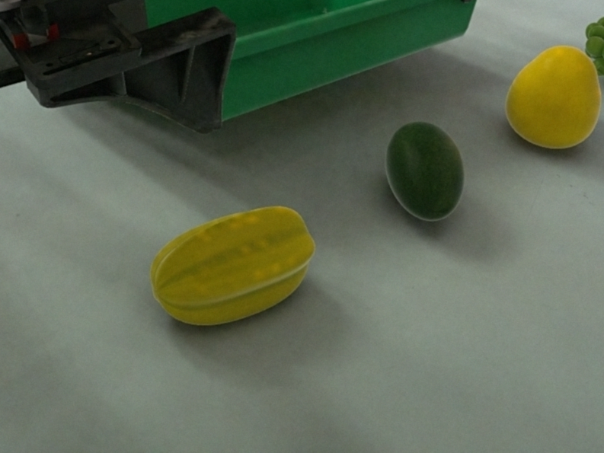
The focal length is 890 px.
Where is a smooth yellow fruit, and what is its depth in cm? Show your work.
Position in the image: (549, 106)
Edge pixels: (521, 136), (594, 63)
Apparent span = sqrt((594 - 521)^2 + (136 - 63)^2) = 103 px
Actual span: about 8.2 cm
Distance from the camera = focal length * actual span / apparent span = 890 * 8.2 / 103 = 70.9 cm
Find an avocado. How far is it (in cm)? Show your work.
Position in the image: (429, 166)
Edge pixels: (386, 170), (464, 170)
Apparent span = 464 - 386 = 78 px
Actual span: about 5.5 cm
Distance from the camera = focal length * actual span / apparent span = 890 * 5.5 / 78 = 62.8 cm
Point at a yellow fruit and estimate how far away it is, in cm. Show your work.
Position in the image: (247, 282)
Edge pixels: (153, 295), (312, 239)
Apparent span = sqrt((312 - 153)^2 + (295 - 239)^2) = 169 px
Actual span: about 10.1 cm
Distance from the camera = focal length * actual span / apparent span = 890 * 10.1 / 169 = 53.2 cm
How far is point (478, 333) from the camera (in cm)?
53.6
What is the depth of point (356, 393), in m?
0.484
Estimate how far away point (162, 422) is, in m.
0.456
